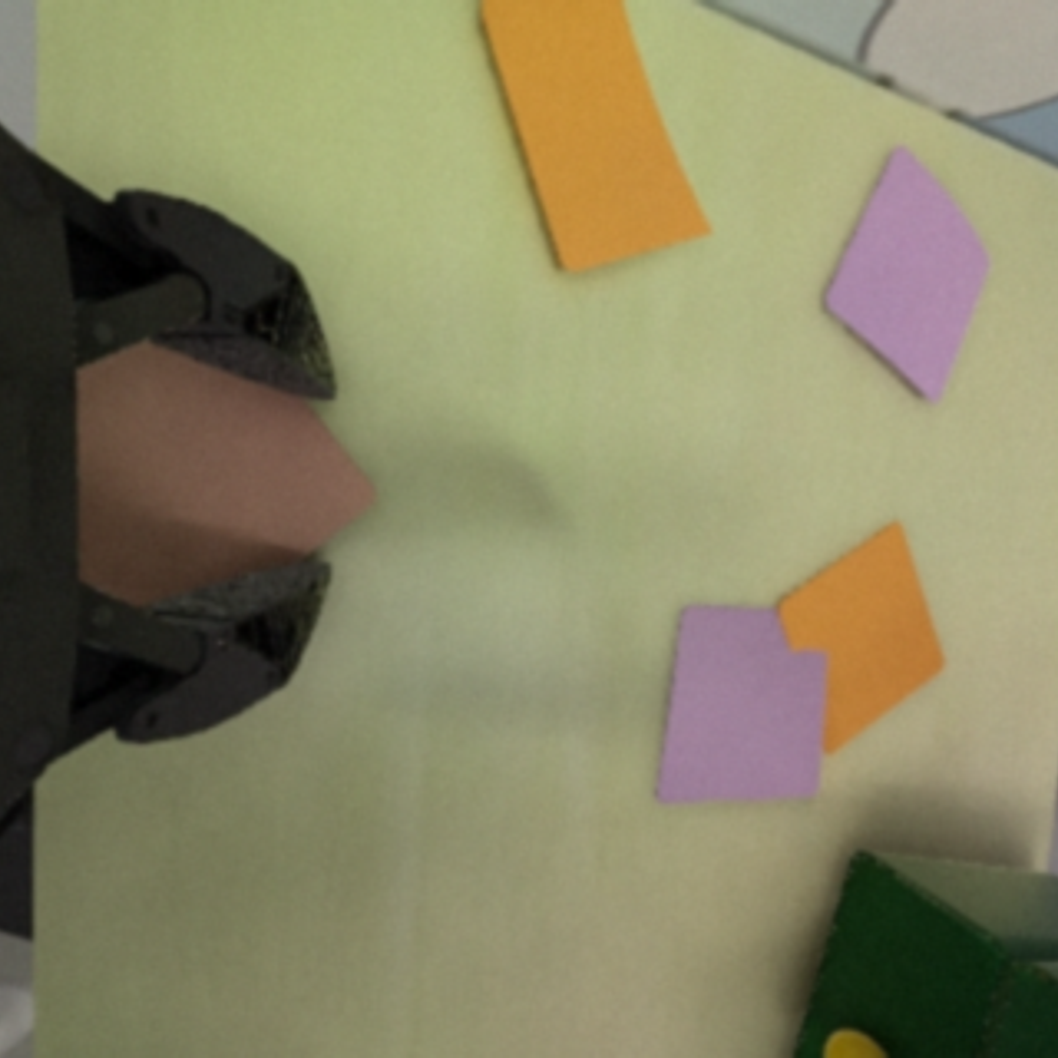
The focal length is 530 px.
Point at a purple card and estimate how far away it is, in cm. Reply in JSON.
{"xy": [768, 719], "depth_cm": 27.3}
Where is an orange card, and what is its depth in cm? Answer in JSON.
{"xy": [593, 123], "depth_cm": 21.6}
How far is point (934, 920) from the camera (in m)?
0.264
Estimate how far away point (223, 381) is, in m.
0.181
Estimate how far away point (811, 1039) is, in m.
0.297
